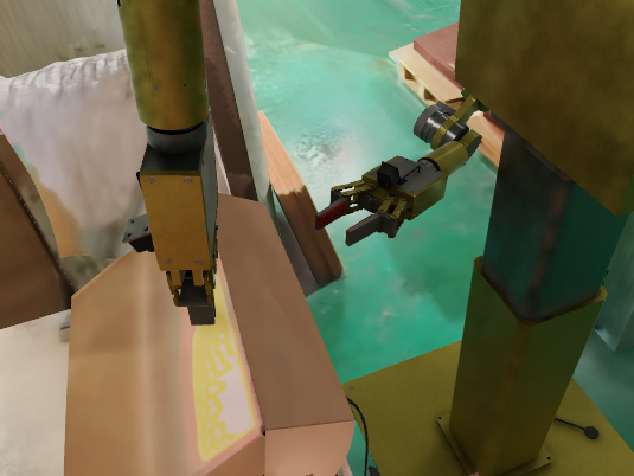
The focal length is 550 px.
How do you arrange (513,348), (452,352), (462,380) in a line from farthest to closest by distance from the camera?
(452,352) > (462,380) > (513,348)

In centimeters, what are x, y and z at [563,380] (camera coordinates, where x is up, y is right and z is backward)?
(-23.7, 40.9, -90.5)

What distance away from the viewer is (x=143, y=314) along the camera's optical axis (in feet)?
2.04

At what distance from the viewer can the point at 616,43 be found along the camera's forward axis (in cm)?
44.1

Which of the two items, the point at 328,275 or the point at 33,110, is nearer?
the point at 33,110

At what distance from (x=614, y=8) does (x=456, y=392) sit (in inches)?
31.83

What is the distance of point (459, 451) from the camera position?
1.14 metres

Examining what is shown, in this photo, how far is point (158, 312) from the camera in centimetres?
60.6

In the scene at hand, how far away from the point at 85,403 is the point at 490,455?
75.1 cm

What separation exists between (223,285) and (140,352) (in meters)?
0.12

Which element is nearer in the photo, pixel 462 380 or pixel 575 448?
pixel 462 380

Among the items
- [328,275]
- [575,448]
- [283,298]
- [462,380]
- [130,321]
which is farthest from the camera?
[328,275]

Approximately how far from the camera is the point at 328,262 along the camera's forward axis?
1.85m

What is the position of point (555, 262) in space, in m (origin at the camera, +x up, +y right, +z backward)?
(-0.030, 0.296, -0.676)

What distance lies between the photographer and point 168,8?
0.31 metres

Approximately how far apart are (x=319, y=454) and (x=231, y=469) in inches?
3.00

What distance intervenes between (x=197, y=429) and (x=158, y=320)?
15.6 cm

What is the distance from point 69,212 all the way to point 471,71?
521 mm

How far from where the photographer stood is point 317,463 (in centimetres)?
45.7

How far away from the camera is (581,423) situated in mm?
1176

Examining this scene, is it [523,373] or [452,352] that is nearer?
[523,373]

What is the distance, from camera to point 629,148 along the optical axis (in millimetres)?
461

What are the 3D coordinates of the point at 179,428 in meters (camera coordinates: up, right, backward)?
(-0.172, -0.125, -0.496)
